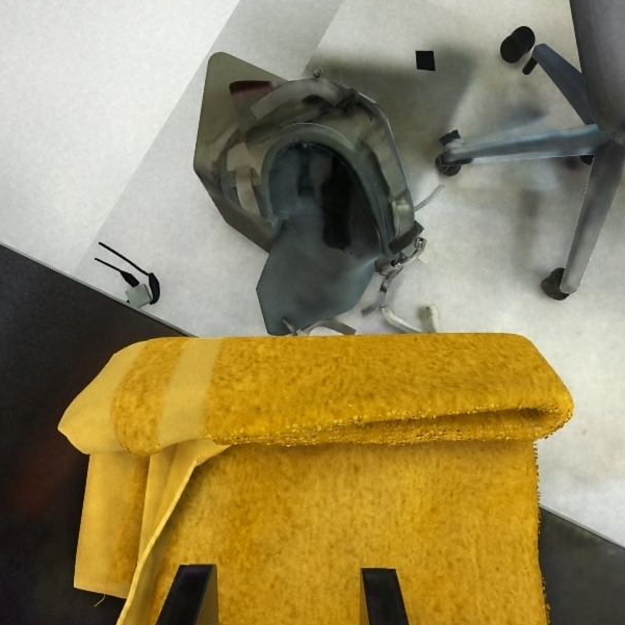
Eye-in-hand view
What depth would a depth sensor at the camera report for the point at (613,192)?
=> ~29.4 in.
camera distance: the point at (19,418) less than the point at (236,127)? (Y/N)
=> Y.
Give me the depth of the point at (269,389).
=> ~4.8 in.
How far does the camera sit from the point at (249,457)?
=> ~5.6 in.
